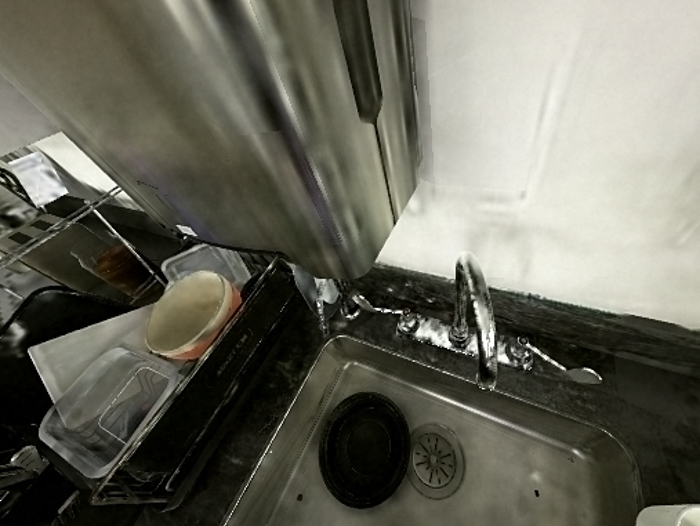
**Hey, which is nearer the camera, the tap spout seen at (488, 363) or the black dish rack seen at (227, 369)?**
Looking at the tap spout seen at (488, 363) and the black dish rack seen at (227, 369), the camera sits closer to the tap spout.

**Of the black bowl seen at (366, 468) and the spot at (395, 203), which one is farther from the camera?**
Given the spot at (395, 203) and the black bowl seen at (366, 468), the farther one from the lens is the black bowl seen at (366, 468).

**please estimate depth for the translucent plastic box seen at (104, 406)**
Looking through the camera, the translucent plastic box seen at (104, 406) is about 20.5 inches away.

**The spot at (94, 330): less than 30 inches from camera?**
Yes.

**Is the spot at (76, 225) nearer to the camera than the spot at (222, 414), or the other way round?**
In the comparison between the spot at (222, 414) and the spot at (76, 225), the closer to the camera is the spot at (222, 414).

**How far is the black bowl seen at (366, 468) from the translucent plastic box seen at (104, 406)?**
The 3D distance between the black bowl seen at (366, 468) and the translucent plastic box seen at (104, 406) comes to 18.7 inches.

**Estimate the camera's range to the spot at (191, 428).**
In this image, the depth of the spot at (191, 428) is roughly 18.3 inches.

